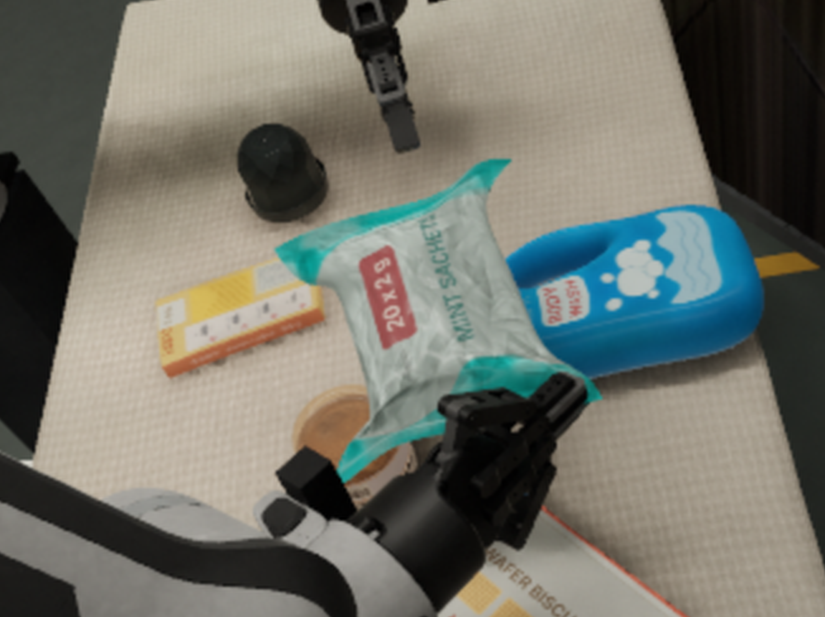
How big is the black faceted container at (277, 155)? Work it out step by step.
True span ≈ 8.1 cm
Opposite edges: (257, 126), (297, 207)
Apparent span = √((297 - 257)² + (207 - 126)²) = 90 px
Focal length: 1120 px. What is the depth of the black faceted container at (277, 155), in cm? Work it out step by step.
Distance from the camera = focal length · true span / apparent span = 1120 · 8.1 / 90 = 100.8 cm
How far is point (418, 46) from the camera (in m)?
1.188
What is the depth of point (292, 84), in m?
1.192
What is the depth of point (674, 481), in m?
0.839
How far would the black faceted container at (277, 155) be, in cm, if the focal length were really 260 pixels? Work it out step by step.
Distance from the camera = focal length · true span / apparent span = 260 · 8.1 / 90 = 23.4 cm
